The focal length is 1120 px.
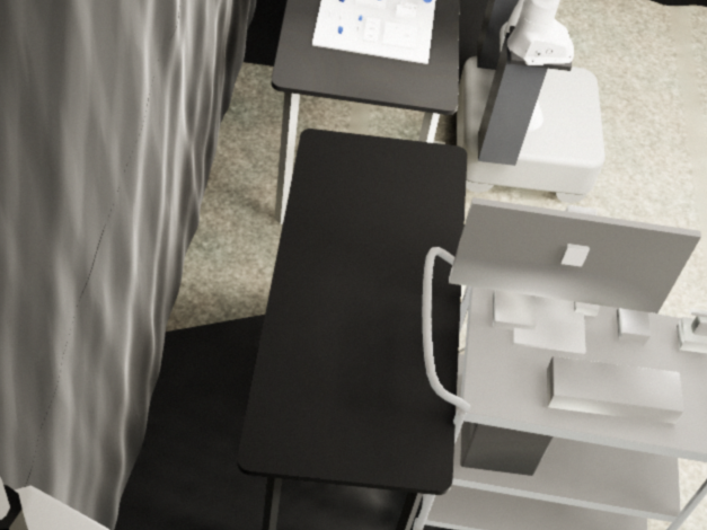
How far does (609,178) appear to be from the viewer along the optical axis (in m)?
4.492

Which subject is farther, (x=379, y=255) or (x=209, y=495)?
(x=209, y=495)

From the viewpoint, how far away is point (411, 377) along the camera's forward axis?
9.763 ft

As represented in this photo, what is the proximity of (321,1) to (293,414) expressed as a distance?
158.1 centimetres

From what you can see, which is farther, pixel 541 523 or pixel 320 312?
pixel 541 523

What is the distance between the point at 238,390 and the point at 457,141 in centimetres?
137.5

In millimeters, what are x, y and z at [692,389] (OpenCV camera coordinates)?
(899, 330, 2988)

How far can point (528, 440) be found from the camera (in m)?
3.024

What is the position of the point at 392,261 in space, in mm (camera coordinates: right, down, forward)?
(112, -11, 3203)

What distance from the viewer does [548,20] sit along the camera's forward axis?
11.903 ft

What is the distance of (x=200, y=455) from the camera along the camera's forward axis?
356.9 centimetres

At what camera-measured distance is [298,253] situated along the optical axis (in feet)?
10.444

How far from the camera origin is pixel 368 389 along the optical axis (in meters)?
2.939

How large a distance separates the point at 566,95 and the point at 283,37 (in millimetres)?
1280

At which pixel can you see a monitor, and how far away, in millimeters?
(545,268), 2924 millimeters

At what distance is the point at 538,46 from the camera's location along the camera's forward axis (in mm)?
3692

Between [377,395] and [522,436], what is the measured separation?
41.6 centimetres
